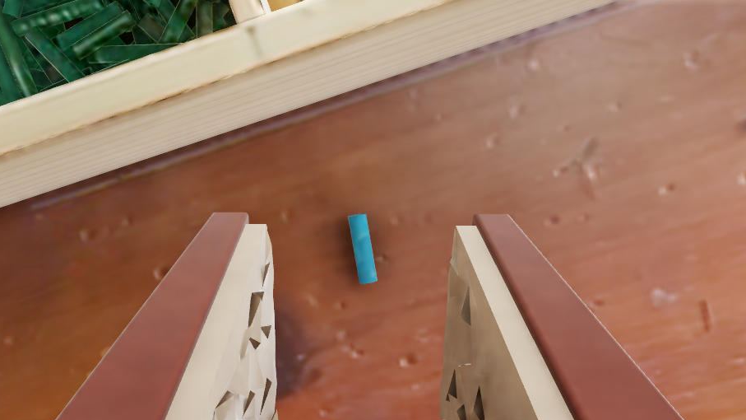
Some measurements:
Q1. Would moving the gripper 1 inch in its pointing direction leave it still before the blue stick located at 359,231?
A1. Yes

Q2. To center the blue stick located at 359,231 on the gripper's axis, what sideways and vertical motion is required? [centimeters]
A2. 0.1 centimeters right; 1.5 centimeters down

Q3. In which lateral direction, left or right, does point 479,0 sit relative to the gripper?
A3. Right

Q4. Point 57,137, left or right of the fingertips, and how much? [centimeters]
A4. 3.7 centimeters left

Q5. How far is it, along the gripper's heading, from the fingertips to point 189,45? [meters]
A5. Approx. 0.023 meters

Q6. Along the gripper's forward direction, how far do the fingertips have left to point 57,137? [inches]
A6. Approx. 0.8 inches

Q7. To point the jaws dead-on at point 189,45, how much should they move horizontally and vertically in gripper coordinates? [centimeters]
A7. 2.0 centimeters left; 2.6 centimeters up

